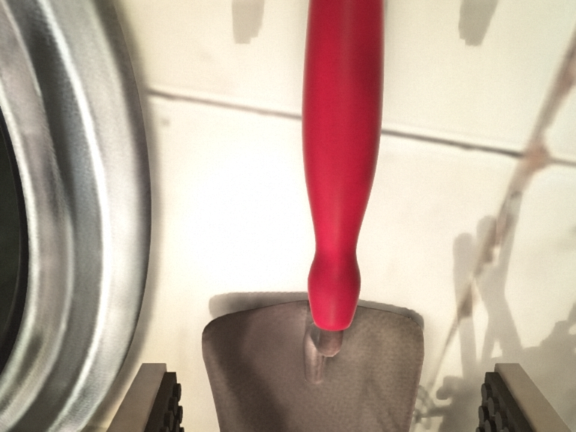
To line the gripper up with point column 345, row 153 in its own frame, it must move 0.04 meters up.
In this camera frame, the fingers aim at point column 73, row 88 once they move up.
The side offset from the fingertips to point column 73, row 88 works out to 0.07 meters to the left.
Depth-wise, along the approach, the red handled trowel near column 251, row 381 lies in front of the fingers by 0.09 meters.
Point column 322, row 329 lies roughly 0.06 meters from the fingertips.
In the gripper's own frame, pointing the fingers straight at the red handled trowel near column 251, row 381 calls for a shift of 0.02 meters to the left and 0.05 meters down.
